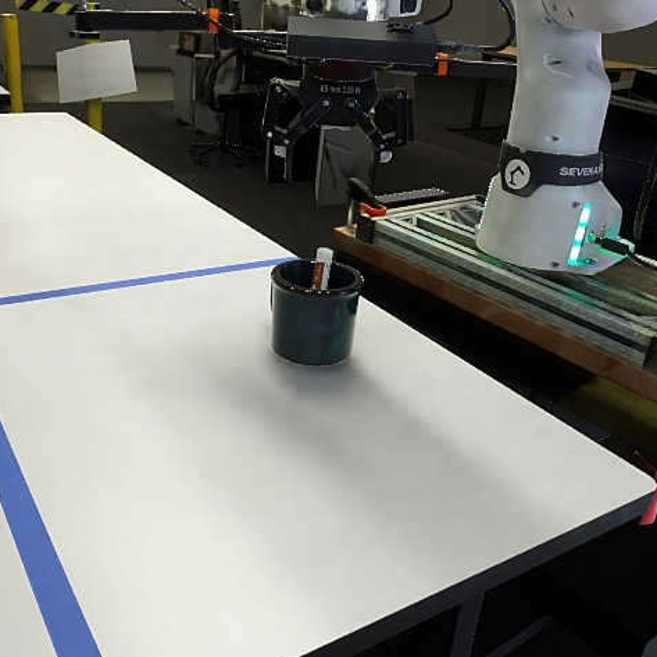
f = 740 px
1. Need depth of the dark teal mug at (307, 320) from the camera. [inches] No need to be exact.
31
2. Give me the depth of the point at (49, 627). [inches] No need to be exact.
19
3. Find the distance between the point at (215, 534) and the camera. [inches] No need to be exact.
22
